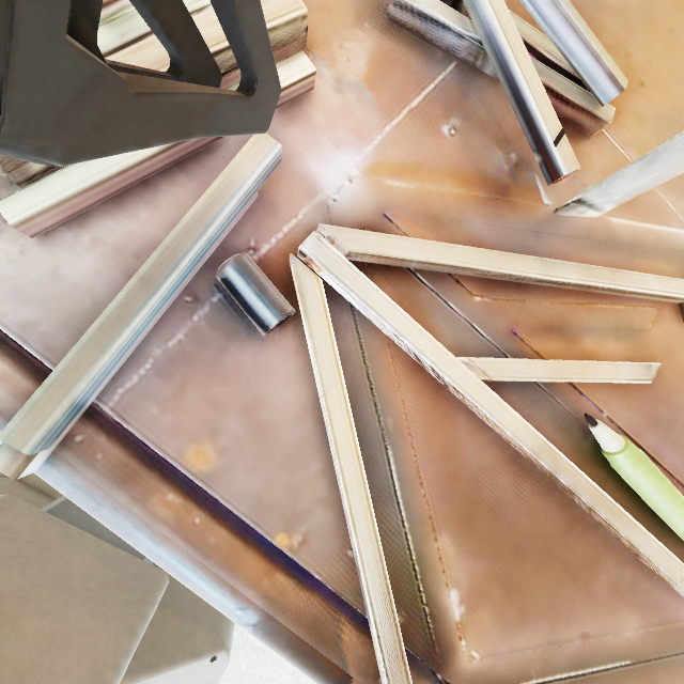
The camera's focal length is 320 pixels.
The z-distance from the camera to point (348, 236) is 154 millimetres.
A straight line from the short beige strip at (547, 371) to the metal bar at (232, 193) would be 178 millimetres long.
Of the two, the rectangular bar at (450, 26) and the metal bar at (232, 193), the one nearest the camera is the metal bar.
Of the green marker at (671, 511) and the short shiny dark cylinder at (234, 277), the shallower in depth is the short shiny dark cylinder.
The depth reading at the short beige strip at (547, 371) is 171 millimetres.
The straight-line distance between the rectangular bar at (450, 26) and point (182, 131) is 194 millimetres.
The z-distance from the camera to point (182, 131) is 71 millimetres.
